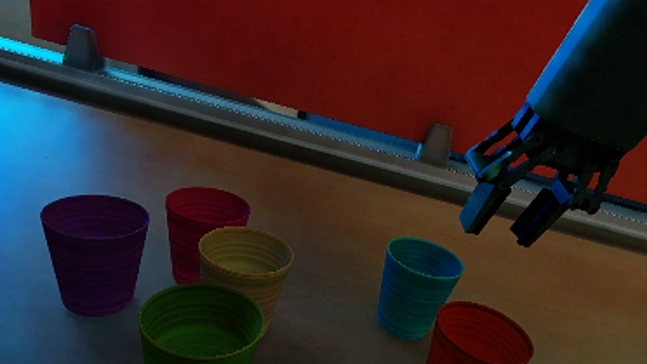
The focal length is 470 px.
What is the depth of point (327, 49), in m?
0.83
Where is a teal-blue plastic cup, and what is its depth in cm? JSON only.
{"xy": [406, 305], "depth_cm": 44.4}
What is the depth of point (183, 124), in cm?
88.7
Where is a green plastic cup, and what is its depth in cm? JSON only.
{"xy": [209, 359], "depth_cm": 27.0}
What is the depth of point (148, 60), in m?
0.88
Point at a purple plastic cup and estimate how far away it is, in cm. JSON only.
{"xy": [96, 241], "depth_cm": 34.8}
